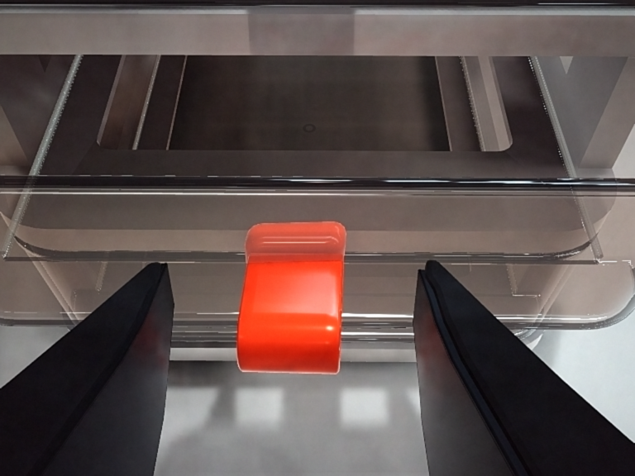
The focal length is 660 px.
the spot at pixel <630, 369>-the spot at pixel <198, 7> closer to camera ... spot at pixel <198, 7>
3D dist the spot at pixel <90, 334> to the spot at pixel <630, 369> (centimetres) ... 14.8
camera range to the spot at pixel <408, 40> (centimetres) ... 9.7
